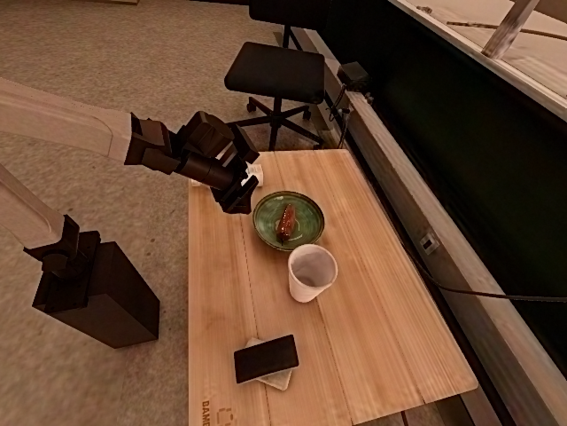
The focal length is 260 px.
- Width of the white cup at pixel (x=308, y=274) please. No need to be exact.
- 4 in.
- Given the white rectangular block at pixel (x=281, y=379) and the red pepper, return the one farther from the camera.
- The red pepper.
- Along its longest axis, how long is the black flat block at pixel (x=244, y=363)? No need to be exact.
- 5 in.
